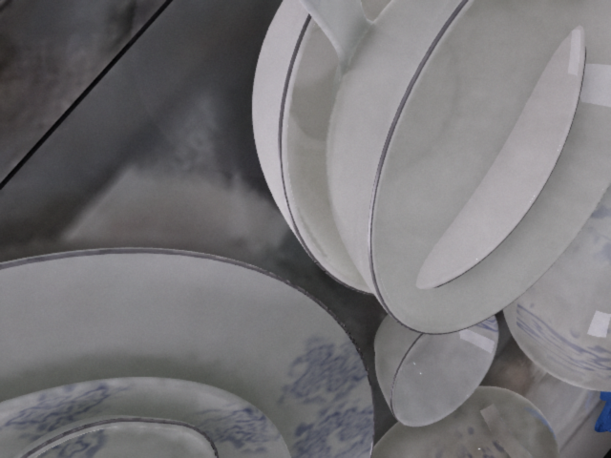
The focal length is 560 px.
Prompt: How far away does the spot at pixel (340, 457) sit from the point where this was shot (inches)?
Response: 10.7 in

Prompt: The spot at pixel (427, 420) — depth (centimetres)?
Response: 28.5 cm

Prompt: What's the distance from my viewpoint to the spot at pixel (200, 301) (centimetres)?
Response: 19.0 cm

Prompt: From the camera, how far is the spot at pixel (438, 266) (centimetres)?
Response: 19.7 cm

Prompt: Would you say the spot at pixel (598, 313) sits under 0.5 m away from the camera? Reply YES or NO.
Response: YES

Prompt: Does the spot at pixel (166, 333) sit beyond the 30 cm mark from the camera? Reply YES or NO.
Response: NO

